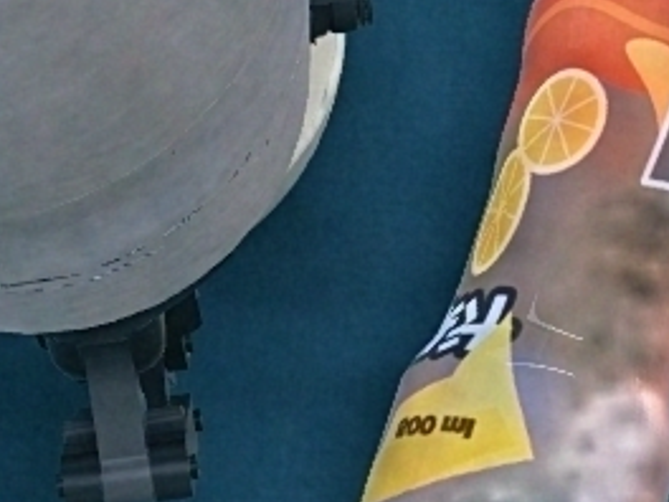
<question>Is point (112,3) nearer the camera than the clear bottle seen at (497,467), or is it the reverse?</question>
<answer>Between the clear bottle seen at (497,467) and point (112,3), the nearer to the camera turns out to be point (112,3).</answer>
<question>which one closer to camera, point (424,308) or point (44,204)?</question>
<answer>Of point (424,308) and point (44,204), the camera is closer to point (44,204).</answer>
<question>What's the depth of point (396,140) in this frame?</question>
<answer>Relative to the camera, point (396,140) sits at a depth of 577 mm.</answer>
